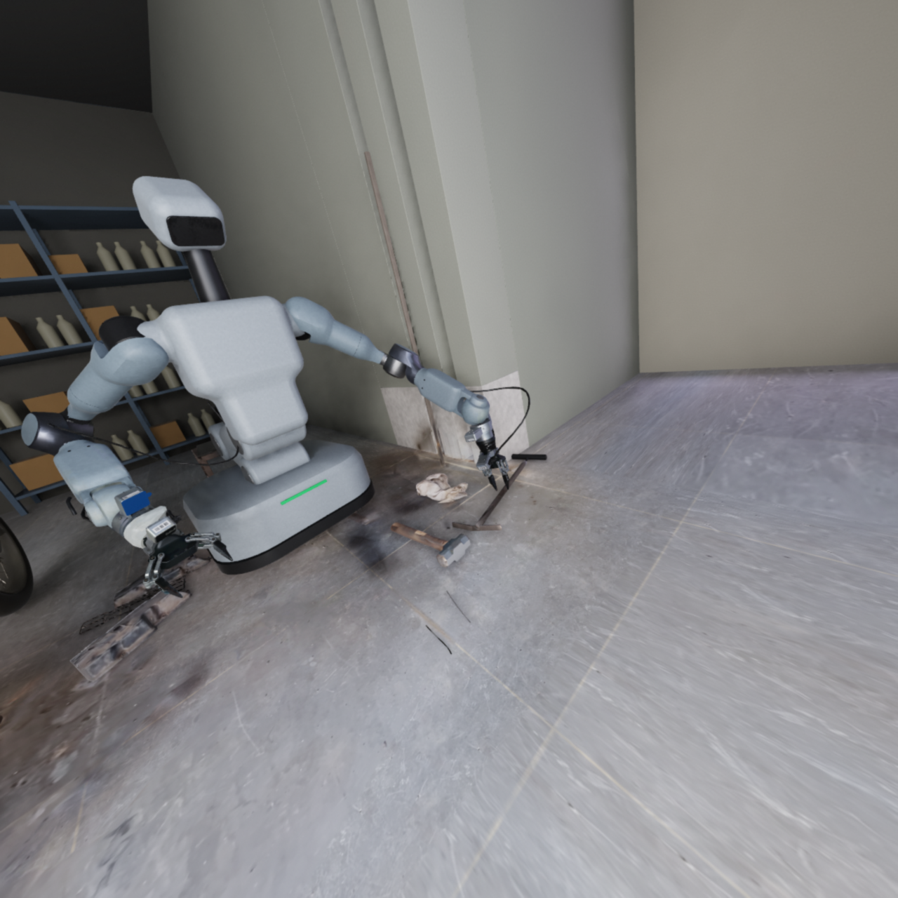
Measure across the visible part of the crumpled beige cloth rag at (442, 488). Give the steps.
Real size ≈ 20.0 cm
Edge pixels: (416, 488), (466, 488)
Size in pixels = 466 - 416 = 50 px
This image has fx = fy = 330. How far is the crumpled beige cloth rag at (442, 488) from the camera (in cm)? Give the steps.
Distance = focal length · real size / size in pixels = 330 · 20.0 / 50 = 132.0 cm
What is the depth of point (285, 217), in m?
1.880
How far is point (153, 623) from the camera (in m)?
0.948
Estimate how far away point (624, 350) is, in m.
2.050
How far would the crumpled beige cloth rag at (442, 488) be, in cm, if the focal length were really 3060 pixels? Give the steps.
Distance = focal length · real size / size in pixels = 3060 · 20.0 / 50 = 1224.0 cm
